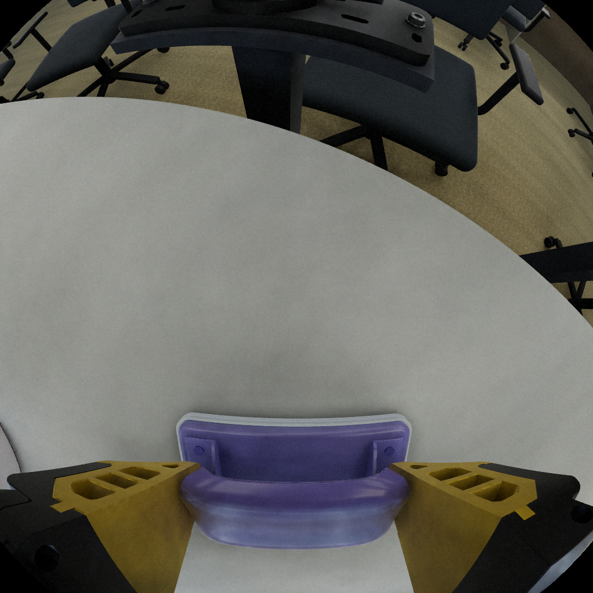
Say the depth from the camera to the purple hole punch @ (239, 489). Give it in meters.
0.057 m
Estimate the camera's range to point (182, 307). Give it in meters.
0.107 m
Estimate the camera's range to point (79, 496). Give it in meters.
0.031 m
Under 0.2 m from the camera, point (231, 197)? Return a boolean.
true
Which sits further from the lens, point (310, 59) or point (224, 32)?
point (310, 59)
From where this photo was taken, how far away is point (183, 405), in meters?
0.106 m
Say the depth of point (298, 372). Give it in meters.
0.108 m
